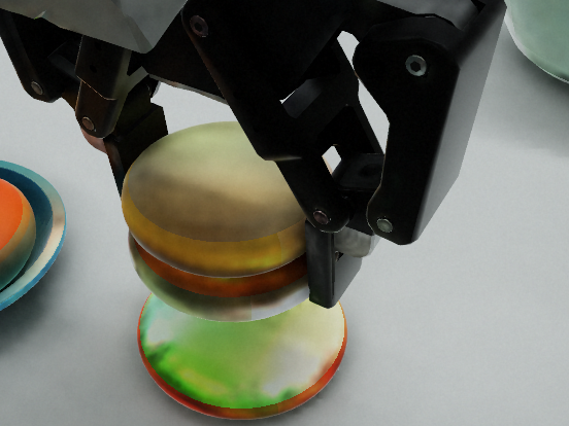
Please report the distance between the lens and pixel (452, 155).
173 mm
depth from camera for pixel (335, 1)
153 mm
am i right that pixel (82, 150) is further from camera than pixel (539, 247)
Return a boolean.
true
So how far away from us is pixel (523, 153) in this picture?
348 mm
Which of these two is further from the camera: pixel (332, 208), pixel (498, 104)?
pixel (498, 104)
